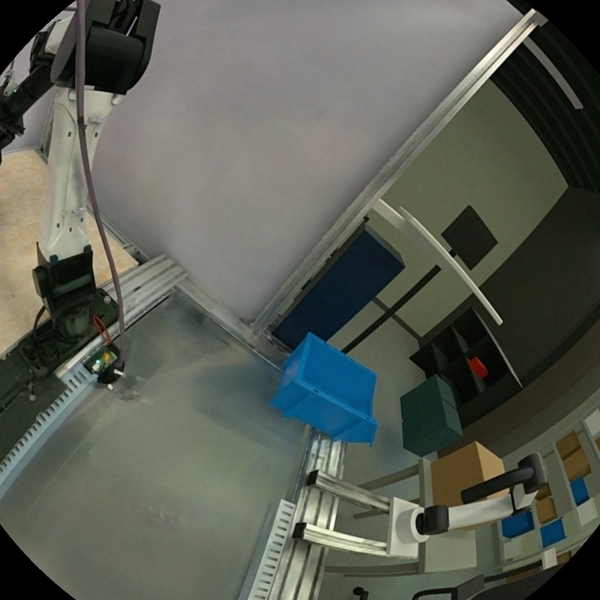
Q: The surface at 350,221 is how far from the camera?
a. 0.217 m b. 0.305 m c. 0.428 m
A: c
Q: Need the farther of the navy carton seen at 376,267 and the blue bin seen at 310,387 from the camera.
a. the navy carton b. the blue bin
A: a
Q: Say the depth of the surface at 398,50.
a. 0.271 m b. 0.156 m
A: a
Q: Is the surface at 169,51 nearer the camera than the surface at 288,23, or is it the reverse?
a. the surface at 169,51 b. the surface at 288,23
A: b
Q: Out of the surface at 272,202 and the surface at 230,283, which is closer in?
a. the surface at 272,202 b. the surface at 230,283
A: a
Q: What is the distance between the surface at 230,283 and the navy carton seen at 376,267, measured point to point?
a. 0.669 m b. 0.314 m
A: b
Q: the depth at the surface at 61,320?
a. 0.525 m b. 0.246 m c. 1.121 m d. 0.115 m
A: b
